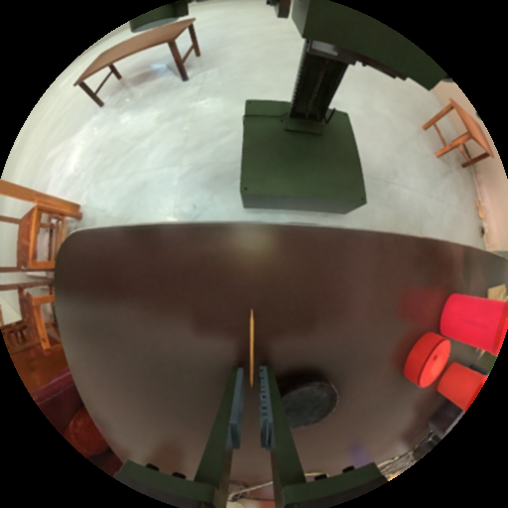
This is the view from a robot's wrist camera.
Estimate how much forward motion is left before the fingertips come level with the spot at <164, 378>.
1.2 cm
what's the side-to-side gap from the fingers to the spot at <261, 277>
Right: 0.6 cm
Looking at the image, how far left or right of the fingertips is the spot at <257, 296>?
Right: 0.3 cm
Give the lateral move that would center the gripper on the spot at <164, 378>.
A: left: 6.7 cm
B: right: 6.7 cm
A
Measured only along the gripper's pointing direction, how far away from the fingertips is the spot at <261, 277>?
1.0 cm
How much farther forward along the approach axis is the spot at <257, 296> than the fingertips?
1.0 cm
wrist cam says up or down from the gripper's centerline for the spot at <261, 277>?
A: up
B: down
A
